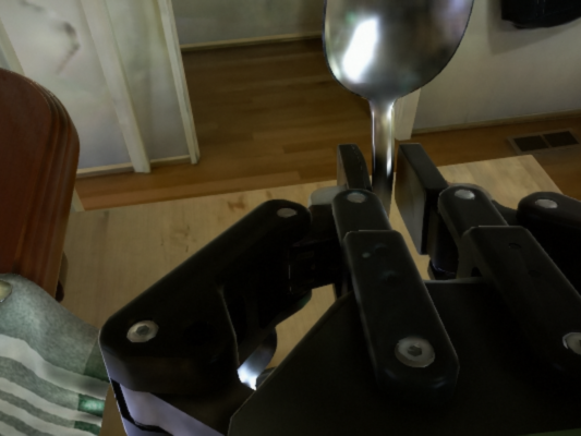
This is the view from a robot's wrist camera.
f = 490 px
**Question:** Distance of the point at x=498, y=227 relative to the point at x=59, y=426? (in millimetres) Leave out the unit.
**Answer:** 274

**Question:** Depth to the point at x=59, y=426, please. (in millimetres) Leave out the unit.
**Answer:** 279

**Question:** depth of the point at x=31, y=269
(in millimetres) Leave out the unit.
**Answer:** 334

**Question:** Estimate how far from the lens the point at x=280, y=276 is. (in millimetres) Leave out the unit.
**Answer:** 123

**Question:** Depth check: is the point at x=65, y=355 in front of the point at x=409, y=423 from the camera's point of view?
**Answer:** no

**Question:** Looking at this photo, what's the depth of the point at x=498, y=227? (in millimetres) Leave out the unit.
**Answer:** 104

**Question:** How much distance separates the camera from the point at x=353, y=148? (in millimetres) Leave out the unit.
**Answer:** 159

